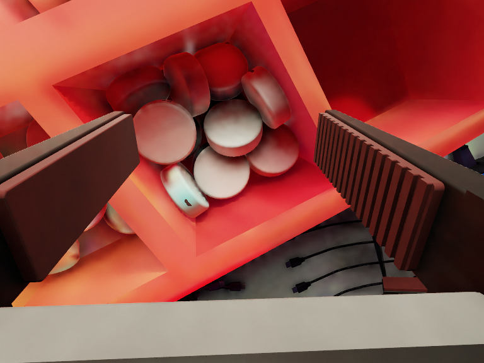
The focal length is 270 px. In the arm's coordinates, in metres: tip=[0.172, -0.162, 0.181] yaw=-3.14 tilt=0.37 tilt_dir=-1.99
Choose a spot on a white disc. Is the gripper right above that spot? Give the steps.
White disc: at (263, 80)
Where the gripper would land: (206, 144)
Gap right in the image ≈ 0.038 m
Gap up in the image ≈ 0.044 m
Image right, in the arm's axes = (cos(yaw), sin(yaw)) = (cos(-3.14), sin(-3.14)) = (-1.000, -0.002)
Image up, in the arm's axes = (-sin(yaw), cos(yaw)) = (0.002, -1.000)
Move = gap right · image right + gap up · image up = 0.038 · (-1.000, -0.002) + 0.044 · (0.002, -1.000) = (-0.038, -0.044) m
New position = tip + move = (0.172, -0.162) + (-0.038, -0.044) = (0.134, -0.206) m
Distance to move = √((-0.038)² + (-0.044)²) = 0.058 m
Lined up (within 0.02 m)? 0.058 ≥ 0.02, so no
